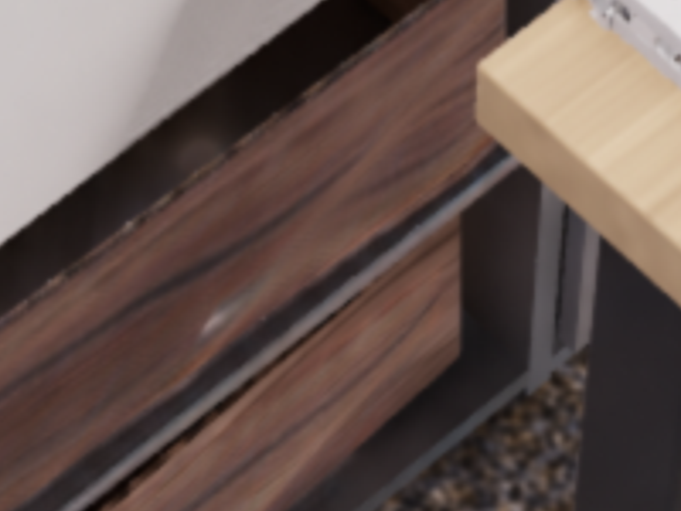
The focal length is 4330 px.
Is the spot at pixel (x=342, y=155) more remote from the camera than the spot at pixel (x=478, y=277)?
no
How far away does the spot at pixel (x=97, y=209) sit from the point where this was shot in cm? Tell me briefly.
It's roughly 140 cm from the lens.
is the camera less than 100 cm away from the spot at pixel (x=291, y=178)
no
Please compute the straight-line distance between the spot at pixel (x=342, y=155) and the spot at pixel (x=291, y=178). Give it in cm. Tell me briefly.
Just about 2 cm.
Quick check: how far is the spot at pixel (x=97, y=209) from the spot at pixel (x=597, y=451) in cm? Tell me briefly.
My estimate is 30 cm.
How far off is the spot at pixel (x=597, y=451) from whoever took this picture in cm? Tell me briefly.
That's 115 cm.
Could you work out the distance between the spot at pixel (x=604, y=427) and the spot at pixel (x=335, y=437) in cm? Tell me briefly.
Looks like 40 cm.
What distance is the spot at pixel (x=604, y=427) from the camera at in cm? Tell me briefly.
Approximately 114 cm.
